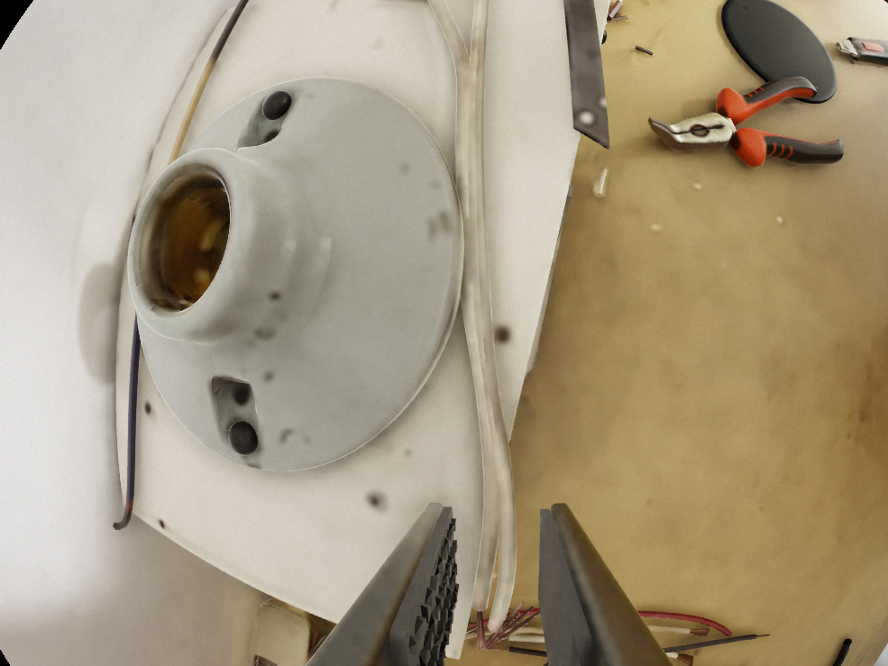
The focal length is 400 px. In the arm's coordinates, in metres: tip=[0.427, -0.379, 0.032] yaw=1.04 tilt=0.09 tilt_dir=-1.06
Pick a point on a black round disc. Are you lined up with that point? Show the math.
Black round disc: at (782, 41)
Where the gripper would land: (499, 536)
Offset right in the picture ≈ 0.205 m
Offset up in the picture ≈ 0.276 m
Picture right, in the arm's axes = (cos(yaw), sin(yaw)) = (cos(1.04), sin(1.04)) = (0.506, 0.862)
Picture up, in the arm's axes = (-sin(yaw), cos(yaw)) = (-0.862, 0.506)
Move = offset right × picture right + offset up × picture up = 0.205 × (0.506, 0.862) + 0.276 × (-0.862, 0.506) = (-0.134, 0.316) m
New position = tip + move = (0.427, -0.379) + (-0.134, 0.316) = (0.293, -0.063) m
Length of the move = √((-0.134)² + 0.316²) = 0.343 m
Lined up (within 0.02 m)? 0.343 ≥ 0.02, so no
